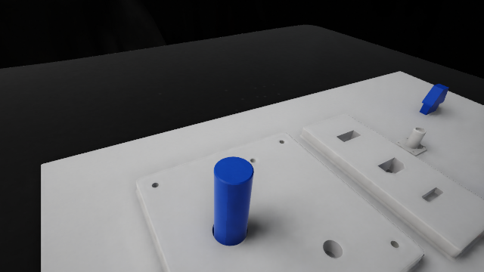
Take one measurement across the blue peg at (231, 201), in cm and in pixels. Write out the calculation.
True span ≈ 1.5 cm
Endpoints: (214, 201), (250, 201)
Span in pixels = 250 − 214 = 36 px
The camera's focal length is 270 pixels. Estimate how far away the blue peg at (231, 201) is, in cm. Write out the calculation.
Distance from the camera = focal length × true span / span in pixels = 270 × 1.5 / 36 = 11.2 cm
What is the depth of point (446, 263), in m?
0.132
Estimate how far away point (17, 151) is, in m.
0.187
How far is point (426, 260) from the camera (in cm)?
13.3
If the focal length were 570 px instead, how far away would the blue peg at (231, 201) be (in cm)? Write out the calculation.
Distance from the camera = focal length × true span / span in pixels = 570 × 1.5 / 36 = 23.8 cm
